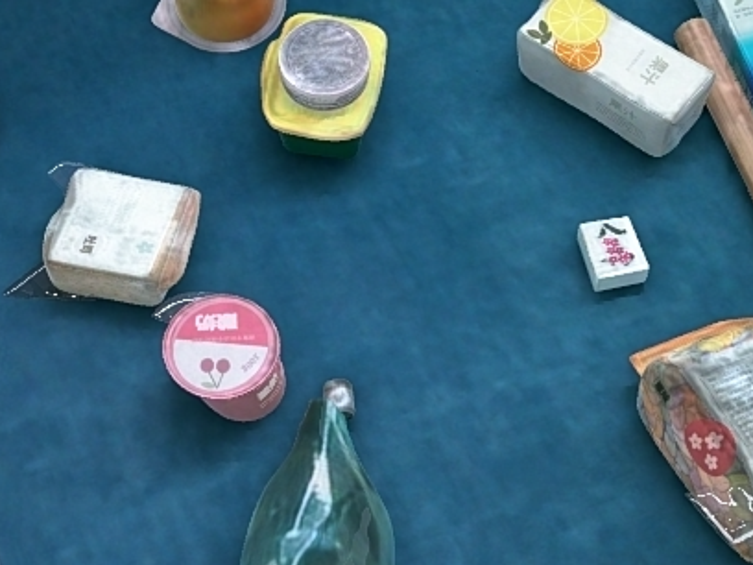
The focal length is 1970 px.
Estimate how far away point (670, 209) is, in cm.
136.5
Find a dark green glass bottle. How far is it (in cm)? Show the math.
Pixel: (312, 540)
Opposite edges: (244, 545), (394, 545)
Apparent size = 394 − 244 = 150 px
True size ≈ 9.2 cm
Depth = focal length × true size / apparent size = 1970 × 9.2 / 150 = 120.8 cm
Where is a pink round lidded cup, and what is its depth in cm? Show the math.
Pixel: (215, 368)
Opposite edges: (175, 314), (283, 392)
Apparent size = √((283 − 175)² + (392 − 314)²) = 133 px
True size ≈ 9.0 cm
Depth = focal length × true size / apparent size = 1970 × 9.0 / 133 = 133.3 cm
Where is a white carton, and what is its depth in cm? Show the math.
Pixel: (585, 43)
Opposite edges: (529, 18), (695, 121)
Apparent size = √((695 − 529)² + (121 − 18)²) = 195 px
True size ≈ 13.4 cm
Depth = focal length × true size / apparent size = 1970 × 13.4 / 195 = 135.4 cm
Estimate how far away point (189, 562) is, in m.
1.264
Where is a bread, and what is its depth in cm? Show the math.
Pixel: (109, 255)
Opposite edges: (109, 298), (129, 175)
Apparent size = √((129 − 109)² + (298 − 175)²) = 125 px
True size ≈ 8.5 cm
Depth = focal length × true size / apparent size = 1970 × 8.5 / 125 = 134.0 cm
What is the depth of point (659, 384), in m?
1.239
